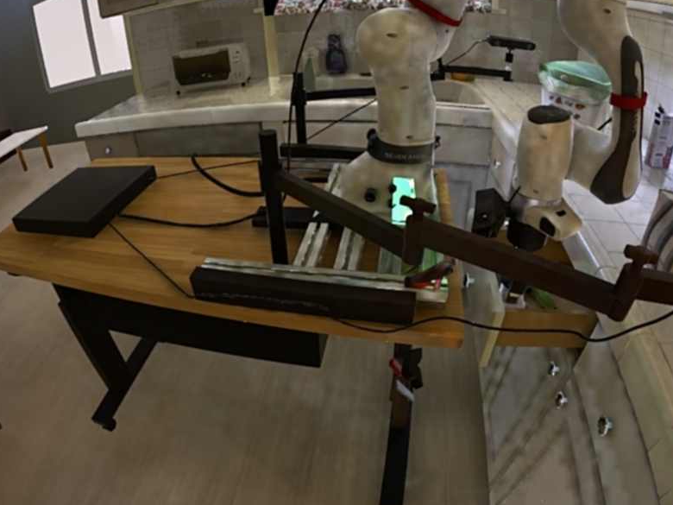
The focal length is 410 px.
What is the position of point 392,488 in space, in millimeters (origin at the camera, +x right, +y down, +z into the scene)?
(178, 715, 1084)

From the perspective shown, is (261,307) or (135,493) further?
(135,493)

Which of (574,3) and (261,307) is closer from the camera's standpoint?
(574,3)

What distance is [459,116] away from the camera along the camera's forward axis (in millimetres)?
1365

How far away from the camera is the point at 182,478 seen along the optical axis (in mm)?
1176

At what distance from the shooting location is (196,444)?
129.6cm

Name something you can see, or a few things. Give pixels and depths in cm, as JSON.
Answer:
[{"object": "box", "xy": [657, 142], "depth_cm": 91.3}]

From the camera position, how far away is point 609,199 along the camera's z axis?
52.1 centimetres

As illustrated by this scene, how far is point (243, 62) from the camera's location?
5.663ft

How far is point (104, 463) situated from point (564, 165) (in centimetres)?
163.9

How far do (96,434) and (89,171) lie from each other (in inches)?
39.94

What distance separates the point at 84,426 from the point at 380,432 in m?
1.171

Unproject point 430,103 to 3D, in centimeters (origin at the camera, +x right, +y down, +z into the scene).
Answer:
(16.8, -26.3, 67.2)

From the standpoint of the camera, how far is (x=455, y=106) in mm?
1379

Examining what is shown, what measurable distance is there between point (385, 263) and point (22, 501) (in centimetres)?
157.8

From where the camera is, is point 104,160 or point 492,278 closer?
point 492,278

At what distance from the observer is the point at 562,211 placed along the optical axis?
22.25 inches

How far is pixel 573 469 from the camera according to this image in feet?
1.890
